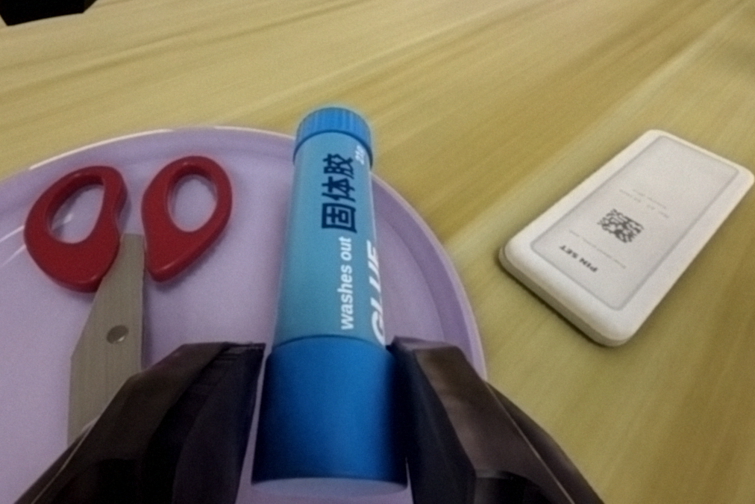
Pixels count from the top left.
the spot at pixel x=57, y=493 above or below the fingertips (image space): below
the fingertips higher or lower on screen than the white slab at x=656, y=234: lower
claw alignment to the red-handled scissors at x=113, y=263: 74 mm left, 12 mm up
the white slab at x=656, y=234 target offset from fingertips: 127 mm right, 19 mm up, 59 mm forward
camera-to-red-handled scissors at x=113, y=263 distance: 125 mm
